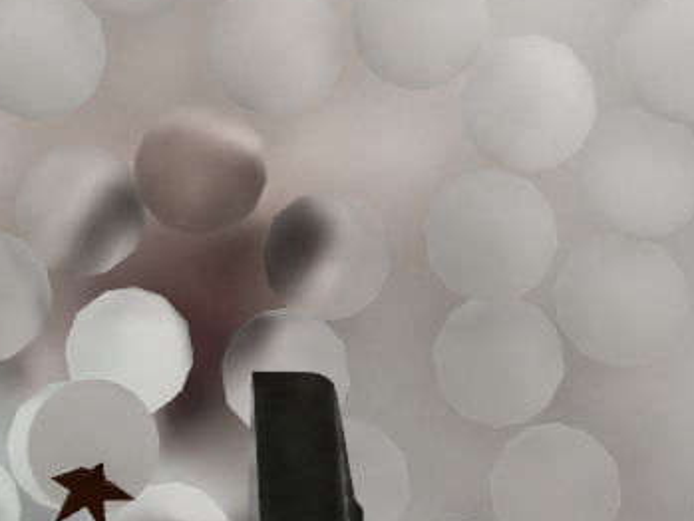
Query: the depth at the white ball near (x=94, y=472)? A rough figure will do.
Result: 18 cm
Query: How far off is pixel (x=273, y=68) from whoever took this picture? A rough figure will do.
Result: 19 cm
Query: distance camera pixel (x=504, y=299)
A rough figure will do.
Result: 20 cm
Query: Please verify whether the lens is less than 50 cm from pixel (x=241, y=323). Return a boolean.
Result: True
